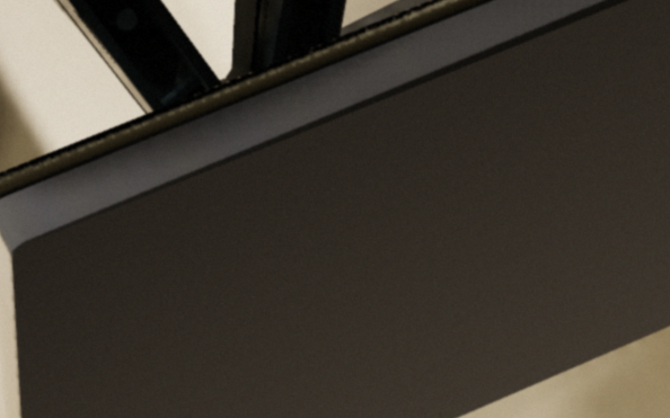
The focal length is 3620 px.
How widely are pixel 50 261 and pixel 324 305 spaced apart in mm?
52

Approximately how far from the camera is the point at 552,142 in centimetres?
40.2

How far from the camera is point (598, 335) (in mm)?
462

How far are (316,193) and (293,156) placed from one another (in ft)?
0.04

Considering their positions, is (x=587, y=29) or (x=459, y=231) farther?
(x=459, y=231)

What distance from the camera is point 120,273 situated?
1.242 feet

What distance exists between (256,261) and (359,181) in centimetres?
1.5

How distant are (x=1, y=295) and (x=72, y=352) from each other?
0.048 feet

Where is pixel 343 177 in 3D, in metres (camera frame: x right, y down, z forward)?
(0.001, -0.003, 0.384)

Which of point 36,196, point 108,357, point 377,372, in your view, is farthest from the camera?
point 377,372

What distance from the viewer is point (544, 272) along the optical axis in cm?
43.5

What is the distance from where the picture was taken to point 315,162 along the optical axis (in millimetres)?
378

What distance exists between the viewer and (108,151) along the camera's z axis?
367mm

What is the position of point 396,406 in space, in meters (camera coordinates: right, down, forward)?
(0.008, 0.025, 0.450)

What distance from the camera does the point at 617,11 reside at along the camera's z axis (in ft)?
1.25

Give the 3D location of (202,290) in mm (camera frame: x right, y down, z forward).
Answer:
(-14, 9, 392)

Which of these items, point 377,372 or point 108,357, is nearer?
point 108,357

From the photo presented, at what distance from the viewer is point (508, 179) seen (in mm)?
405

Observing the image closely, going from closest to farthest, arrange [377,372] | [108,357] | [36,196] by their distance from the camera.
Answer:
1. [36,196]
2. [108,357]
3. [377,372]

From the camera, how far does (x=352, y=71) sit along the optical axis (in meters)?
0.37

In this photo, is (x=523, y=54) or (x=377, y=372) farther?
(x=377, y=372)

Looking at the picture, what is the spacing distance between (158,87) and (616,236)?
0.195 feet
